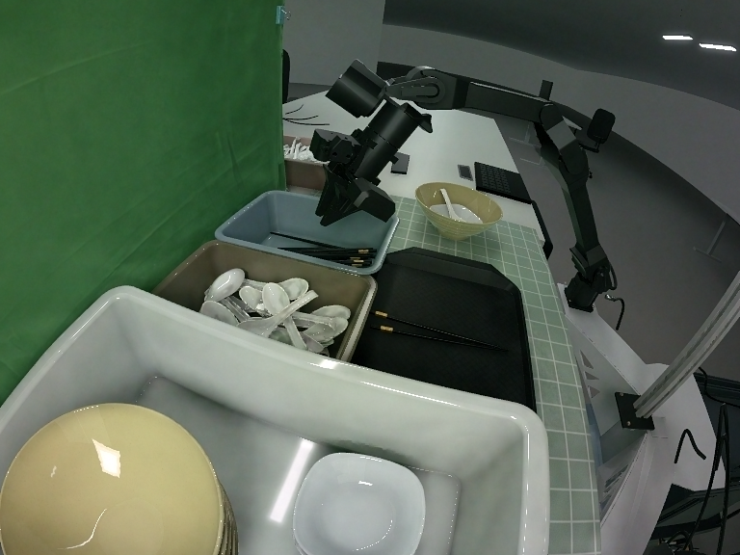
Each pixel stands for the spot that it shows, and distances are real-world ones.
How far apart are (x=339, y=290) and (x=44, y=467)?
46.3 centimetres

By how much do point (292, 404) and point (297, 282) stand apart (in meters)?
0.229

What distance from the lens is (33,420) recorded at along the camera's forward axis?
0.213 m

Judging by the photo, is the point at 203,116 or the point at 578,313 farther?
the point at 578,313

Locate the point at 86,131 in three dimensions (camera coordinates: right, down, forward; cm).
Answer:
(-31.1, -16.0, 26.0)

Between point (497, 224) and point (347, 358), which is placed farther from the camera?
point (497, 224)

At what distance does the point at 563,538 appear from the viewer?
29.3cm

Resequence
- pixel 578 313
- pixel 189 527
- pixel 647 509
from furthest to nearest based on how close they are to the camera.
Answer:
pixel 578 313 → pixel 647 509 → pixel 189 527

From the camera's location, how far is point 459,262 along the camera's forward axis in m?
0.675

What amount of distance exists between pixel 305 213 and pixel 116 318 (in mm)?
456

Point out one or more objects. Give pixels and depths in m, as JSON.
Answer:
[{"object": "white spoon", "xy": [268, 327], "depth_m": 0.470}, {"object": "yellow bowl", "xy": [451, 227], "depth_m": 0.745}, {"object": "black chopstick", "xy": [381, 327], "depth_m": 0.544}]

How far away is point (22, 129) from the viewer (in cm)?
18.0

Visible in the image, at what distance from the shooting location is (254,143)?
63.4 cm

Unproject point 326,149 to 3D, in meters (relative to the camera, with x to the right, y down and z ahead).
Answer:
(-0.055, -0.161, 0.410)

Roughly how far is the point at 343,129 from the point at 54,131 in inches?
56.34

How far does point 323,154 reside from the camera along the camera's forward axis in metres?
0.418

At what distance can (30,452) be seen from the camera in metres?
0.175

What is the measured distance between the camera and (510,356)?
528 mm
